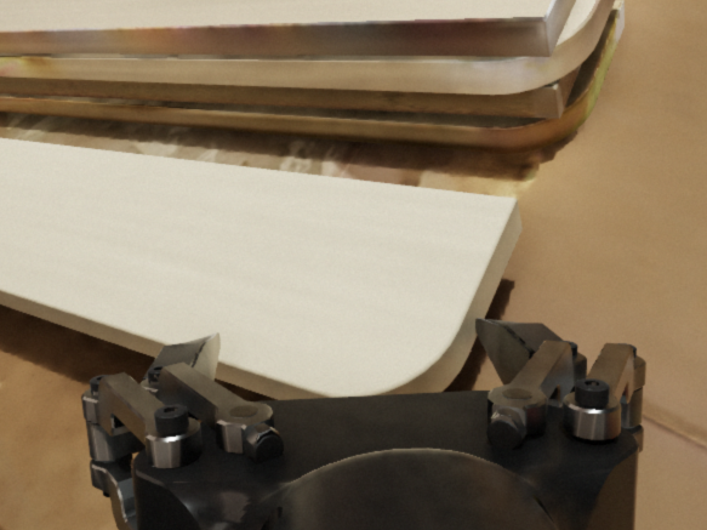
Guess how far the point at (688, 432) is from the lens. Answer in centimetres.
Around 22.8 centimetres.

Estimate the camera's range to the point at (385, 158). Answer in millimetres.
Maybe 359 millimetres.

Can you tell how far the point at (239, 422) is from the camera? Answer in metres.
Estimated at 0.122 metres.

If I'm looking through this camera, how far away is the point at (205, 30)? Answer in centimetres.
It's 35.4 centimetres away.

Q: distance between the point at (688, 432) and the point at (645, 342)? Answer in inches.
roughly 1.4 inches

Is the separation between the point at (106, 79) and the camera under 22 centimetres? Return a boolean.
false

